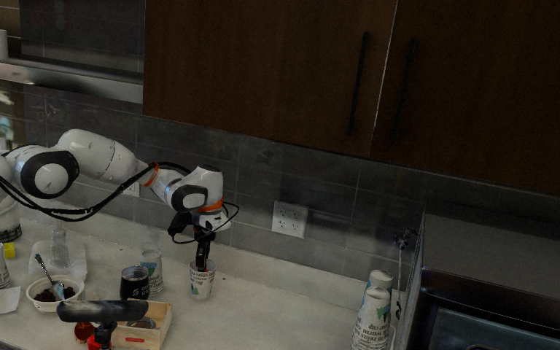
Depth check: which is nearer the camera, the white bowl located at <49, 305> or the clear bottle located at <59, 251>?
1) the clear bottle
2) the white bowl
2
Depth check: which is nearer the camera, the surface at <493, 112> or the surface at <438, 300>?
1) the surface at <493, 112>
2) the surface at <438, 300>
2
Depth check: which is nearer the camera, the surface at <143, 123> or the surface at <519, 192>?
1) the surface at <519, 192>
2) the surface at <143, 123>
1
